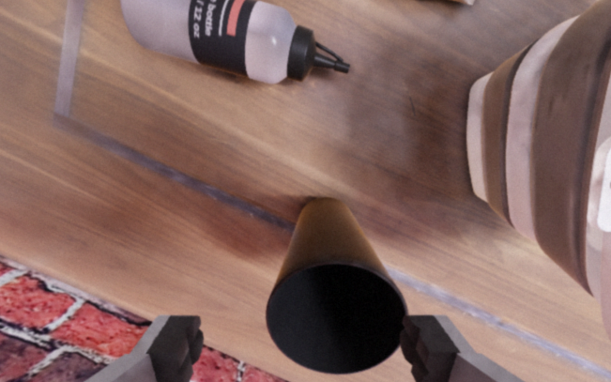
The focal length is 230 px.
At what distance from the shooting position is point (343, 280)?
0.241 meters

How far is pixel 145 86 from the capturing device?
0.275 m

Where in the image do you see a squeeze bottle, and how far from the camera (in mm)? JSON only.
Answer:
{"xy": [198, 10], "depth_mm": 198}

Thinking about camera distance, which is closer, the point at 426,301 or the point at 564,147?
the point at 564,147

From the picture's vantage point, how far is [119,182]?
30.6 cm

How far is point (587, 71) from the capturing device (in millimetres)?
123

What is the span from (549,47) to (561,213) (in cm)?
10.7

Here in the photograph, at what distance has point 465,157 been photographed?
281mm

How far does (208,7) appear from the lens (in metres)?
0.198

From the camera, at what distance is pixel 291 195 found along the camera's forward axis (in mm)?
301

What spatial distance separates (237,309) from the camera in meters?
0.351

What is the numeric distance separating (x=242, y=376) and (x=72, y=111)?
45.0cm

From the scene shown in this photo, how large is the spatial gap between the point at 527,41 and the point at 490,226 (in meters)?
0.201

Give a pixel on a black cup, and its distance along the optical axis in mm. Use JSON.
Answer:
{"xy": [330, 272], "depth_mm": 259}

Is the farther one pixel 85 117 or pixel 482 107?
pixel 85 117

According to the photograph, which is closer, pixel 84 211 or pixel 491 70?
pixel 491 70

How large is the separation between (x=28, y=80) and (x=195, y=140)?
21.5 cm

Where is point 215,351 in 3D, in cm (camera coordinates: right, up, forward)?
(-15.3, -27.2, 37.4)

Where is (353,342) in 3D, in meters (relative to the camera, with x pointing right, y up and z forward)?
(0.036, -0.116, 0.175)
